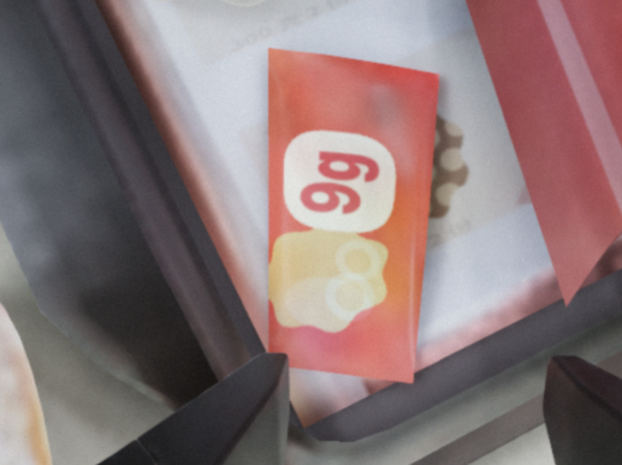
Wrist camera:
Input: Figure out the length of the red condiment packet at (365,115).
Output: Approx. 8.2cm
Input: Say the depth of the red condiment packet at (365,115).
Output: Approx. 18.2cm
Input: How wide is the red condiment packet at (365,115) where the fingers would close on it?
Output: Approx. 4.1cm
